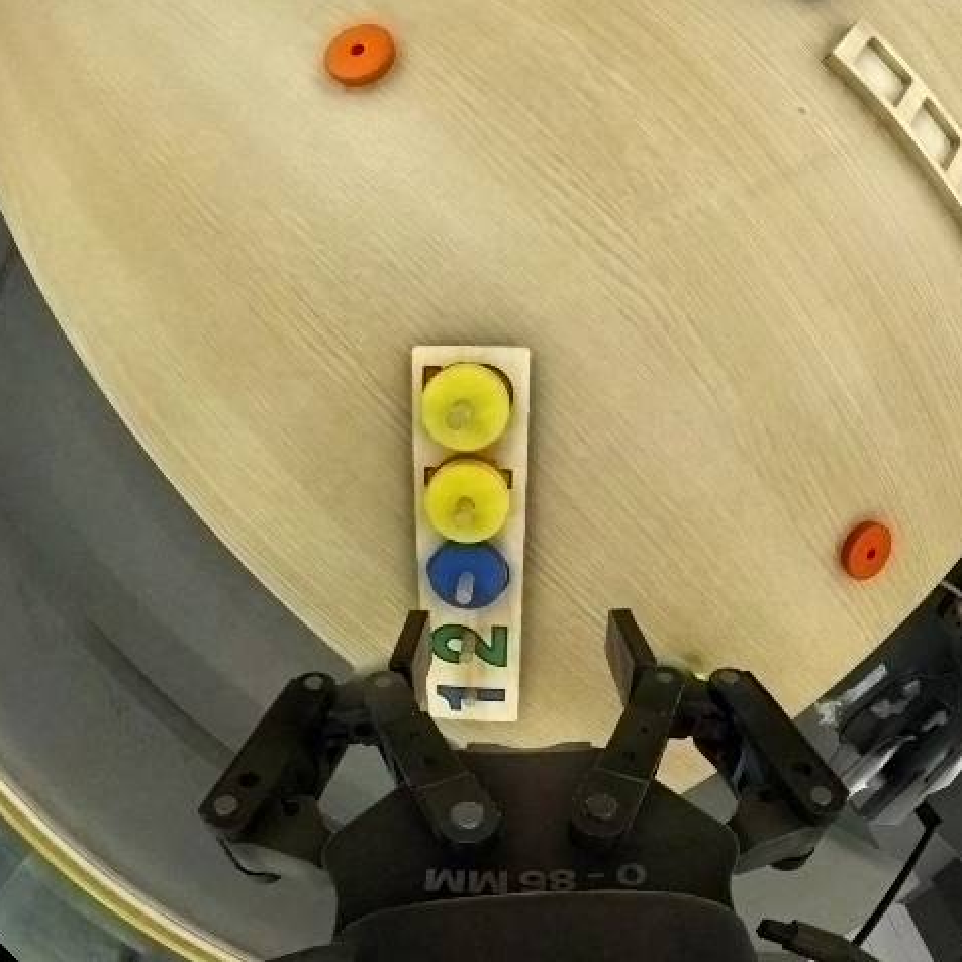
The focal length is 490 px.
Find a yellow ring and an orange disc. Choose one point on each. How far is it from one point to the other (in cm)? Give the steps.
Yellow ring: at (447, 492), depth ≈ 20.8 cm
Orange disc: at (366, 53), depth ≈ 18.5 cm
Difference across the image ≈ 22.1 cm
Depth difference = 20.8 − 18.5 = 2.3 cm
Straight-line distance = √(difference across the image² + depth difference²) = √(22.1² + 2.3²) = 22.2 cm
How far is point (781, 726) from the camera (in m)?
0.096
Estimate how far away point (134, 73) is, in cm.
19.0
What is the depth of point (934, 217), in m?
0.199
